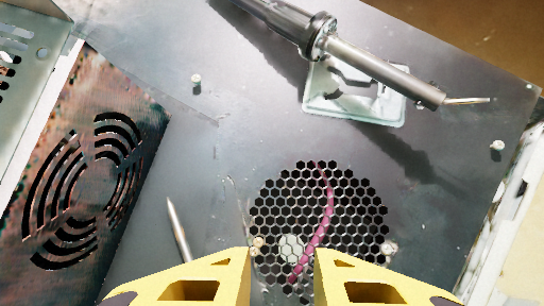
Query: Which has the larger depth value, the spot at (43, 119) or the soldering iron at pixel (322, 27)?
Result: the soldering iron at pixel (322, 27)
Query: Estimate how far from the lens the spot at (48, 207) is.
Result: around 4.9 in
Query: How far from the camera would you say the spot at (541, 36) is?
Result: around 14.9 in
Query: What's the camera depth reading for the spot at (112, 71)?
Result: around 5.3 in
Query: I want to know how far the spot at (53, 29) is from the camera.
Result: around 4.5 in
